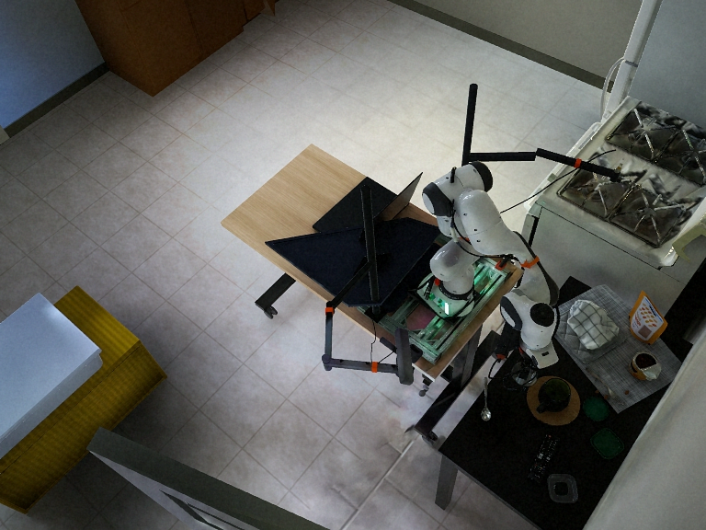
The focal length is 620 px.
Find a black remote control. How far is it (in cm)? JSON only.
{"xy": [543, 453], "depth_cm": 208.2}
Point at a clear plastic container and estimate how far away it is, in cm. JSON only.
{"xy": [573, 484], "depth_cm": 203.1}
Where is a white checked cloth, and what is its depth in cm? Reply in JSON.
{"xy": [601, 335], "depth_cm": 226.8}
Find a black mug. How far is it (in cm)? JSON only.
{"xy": [557, 389], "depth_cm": 219.1}
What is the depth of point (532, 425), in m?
2.160
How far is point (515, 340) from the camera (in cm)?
189.4
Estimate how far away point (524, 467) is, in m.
2.082
